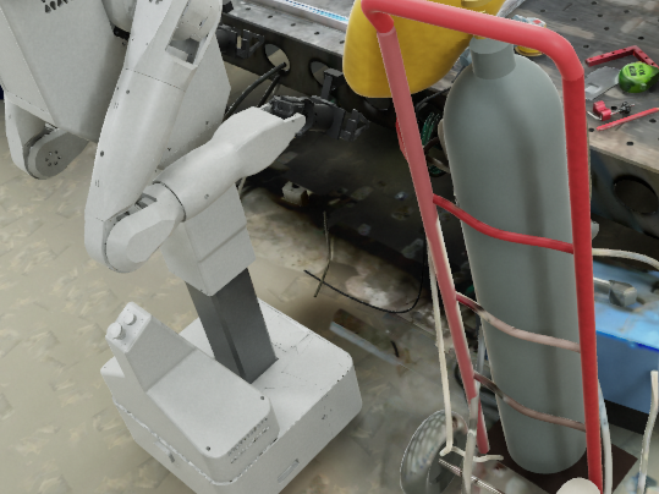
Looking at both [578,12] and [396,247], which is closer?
[578,12]

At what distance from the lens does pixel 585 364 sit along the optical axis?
176.9cm

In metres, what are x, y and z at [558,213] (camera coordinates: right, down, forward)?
(0.421, -0.062, 1.633)

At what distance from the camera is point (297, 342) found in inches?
97.63

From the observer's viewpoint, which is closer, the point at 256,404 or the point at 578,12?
the point at 256,404

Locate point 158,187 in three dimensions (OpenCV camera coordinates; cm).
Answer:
(-31.3, -10.9, 164.4)

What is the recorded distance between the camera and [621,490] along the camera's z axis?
7.416 feet

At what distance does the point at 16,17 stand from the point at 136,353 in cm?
85.3

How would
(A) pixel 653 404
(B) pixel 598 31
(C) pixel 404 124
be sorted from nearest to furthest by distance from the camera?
(C) pixel 404 124 < (A) pixel 653 404 < (B) pixel 598 31

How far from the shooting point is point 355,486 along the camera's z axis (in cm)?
240.6

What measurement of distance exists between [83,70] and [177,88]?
0.660 ft

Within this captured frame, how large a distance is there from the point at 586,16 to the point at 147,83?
1389mm

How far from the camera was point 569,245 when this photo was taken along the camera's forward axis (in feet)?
5.072

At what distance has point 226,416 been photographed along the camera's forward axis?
2.166 m

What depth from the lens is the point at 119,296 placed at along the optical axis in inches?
122.30

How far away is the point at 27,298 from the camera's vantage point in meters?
3.177

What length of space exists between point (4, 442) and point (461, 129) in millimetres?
1887
